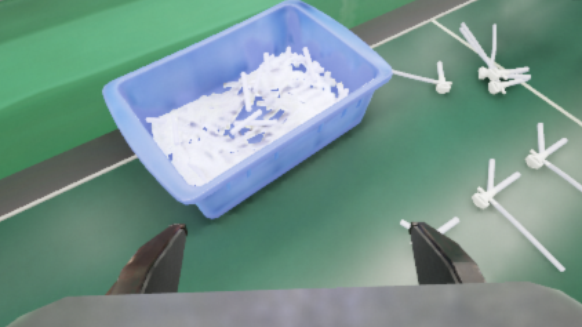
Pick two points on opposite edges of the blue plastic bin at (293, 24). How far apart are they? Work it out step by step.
Physical size ≈ 13.8 cm
Opposite edges: (212, 36), (298, 164)
Size in pixels = sqrt((298 - 212)^2 + (164 - 36)^2) = 154 px
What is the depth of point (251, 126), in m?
0.321
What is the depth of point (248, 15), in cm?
43.5
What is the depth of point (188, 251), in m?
0.267
